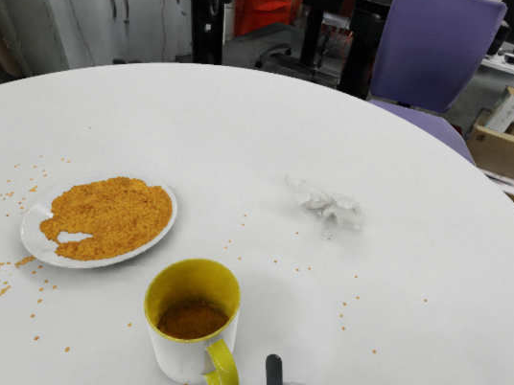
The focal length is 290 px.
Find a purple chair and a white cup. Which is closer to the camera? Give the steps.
Purple chair: pixel (416, 34), depth: about 133.5 cm
White cup: pixel (181, 321), depth: about 30.2 cm
Comparison: 30.2 < 133.5
Closer: white cup
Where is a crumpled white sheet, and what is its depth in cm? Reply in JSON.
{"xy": [332, 204], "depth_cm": 49.1}
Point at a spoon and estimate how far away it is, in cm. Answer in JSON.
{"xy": [273, 364], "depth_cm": 20.7}
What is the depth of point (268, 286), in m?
0.388
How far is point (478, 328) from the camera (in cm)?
39.2
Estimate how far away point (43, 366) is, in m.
0.284
